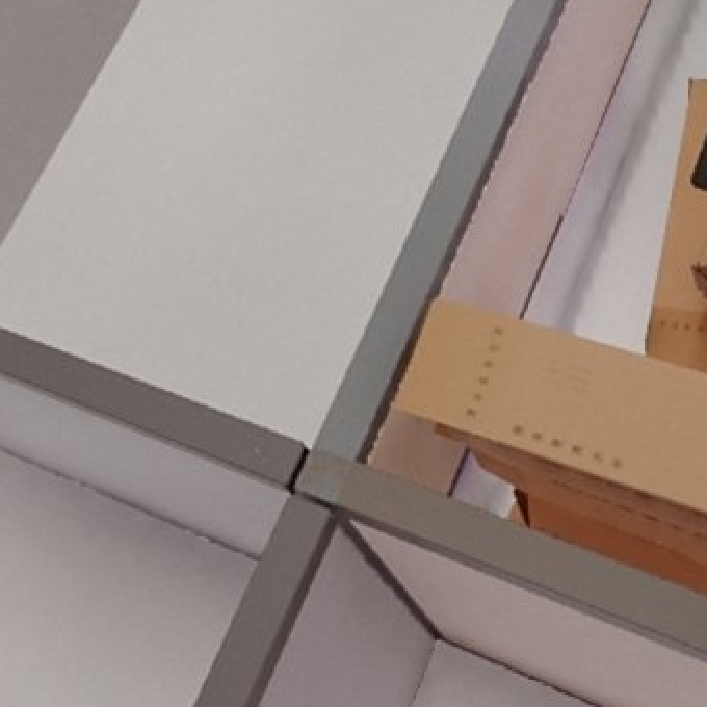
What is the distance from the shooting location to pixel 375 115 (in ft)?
3.809

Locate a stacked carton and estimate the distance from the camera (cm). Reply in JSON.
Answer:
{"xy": [651, 410], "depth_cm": 59.8}

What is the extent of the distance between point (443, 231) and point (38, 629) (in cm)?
53.7

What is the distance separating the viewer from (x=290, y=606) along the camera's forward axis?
2.127ft

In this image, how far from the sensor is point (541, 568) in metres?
0.629

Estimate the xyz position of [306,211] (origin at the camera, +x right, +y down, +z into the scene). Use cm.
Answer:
(-4.2, -12.9, 113.8)

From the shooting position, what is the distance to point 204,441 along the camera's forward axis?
2.267 ft

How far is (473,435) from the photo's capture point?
62.8 centimetres

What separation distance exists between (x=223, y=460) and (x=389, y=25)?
639 millimetres

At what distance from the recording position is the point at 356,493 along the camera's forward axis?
663mm

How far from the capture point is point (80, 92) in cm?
220.0

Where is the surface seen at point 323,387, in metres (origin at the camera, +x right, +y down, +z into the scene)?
(-0.026, 0.027, 1.069)

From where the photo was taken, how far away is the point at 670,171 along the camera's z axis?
107.6cm
